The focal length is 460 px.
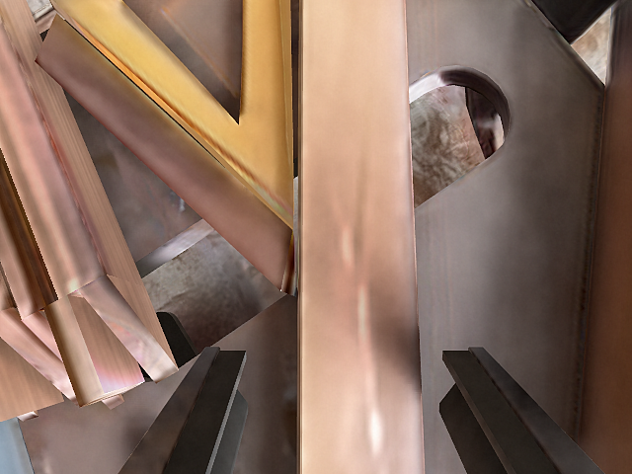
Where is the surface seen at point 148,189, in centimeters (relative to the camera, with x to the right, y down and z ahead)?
(-6.5, -1.9, 17.8)

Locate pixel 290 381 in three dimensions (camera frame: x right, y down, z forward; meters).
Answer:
(-0.009, 0.052, 0.165)

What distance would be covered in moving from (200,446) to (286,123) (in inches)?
4.67

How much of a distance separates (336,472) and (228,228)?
8.0 cm

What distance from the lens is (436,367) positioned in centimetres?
16.6

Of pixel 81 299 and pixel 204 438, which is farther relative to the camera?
pixel 81 299

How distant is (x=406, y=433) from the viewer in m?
0.134

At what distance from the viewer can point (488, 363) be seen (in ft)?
0.396

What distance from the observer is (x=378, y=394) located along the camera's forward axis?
0.445 ft

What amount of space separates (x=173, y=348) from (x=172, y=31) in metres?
0.815

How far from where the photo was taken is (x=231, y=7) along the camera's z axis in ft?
0.633

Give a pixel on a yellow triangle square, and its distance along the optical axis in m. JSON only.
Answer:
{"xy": [259, 231], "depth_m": 0.152}

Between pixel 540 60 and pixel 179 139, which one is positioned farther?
pixel 540 60

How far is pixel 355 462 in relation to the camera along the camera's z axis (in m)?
0.132

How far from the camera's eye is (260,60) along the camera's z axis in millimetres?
177

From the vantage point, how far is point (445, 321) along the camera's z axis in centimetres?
16.9

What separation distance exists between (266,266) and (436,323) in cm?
6.8

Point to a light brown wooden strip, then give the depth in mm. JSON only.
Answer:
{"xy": [337, 118], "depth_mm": 151}

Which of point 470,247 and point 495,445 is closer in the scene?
point 495,445
